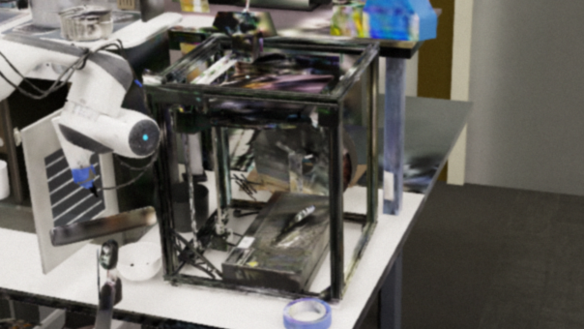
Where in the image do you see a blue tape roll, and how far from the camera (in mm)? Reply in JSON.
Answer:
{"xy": [308, 306], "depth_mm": 2015}

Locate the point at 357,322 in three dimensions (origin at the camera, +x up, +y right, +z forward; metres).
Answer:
(-0.333, 0.138, 1.991)

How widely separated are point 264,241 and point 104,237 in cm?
42.3

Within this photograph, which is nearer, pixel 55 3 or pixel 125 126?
pixel 125 126

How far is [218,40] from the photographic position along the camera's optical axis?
226.7cm

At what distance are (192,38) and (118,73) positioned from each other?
68.6cm

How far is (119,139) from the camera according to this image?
1720mm

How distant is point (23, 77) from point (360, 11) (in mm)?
923

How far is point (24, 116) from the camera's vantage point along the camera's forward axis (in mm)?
2338

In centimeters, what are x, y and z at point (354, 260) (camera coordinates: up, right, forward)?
(-22.0, 14.2, 215.7)

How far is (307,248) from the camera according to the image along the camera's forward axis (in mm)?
2122

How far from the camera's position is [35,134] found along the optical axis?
1.936m

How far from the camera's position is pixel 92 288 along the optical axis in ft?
6.998

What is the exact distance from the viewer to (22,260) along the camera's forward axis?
226.2cm

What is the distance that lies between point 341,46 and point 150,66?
0.466 metres

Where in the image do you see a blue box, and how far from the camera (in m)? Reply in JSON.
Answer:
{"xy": [413, 9], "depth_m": 2.167}

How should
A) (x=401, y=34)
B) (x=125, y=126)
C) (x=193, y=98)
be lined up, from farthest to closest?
1. (x=401, y=34)
2. (x=193, y=98)
3. (x=125, y=126)

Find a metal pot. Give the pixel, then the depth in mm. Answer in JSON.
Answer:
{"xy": [91, 28], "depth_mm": 2085}

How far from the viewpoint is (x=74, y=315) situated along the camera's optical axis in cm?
365.8

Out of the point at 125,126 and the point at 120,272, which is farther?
the point at 120,272
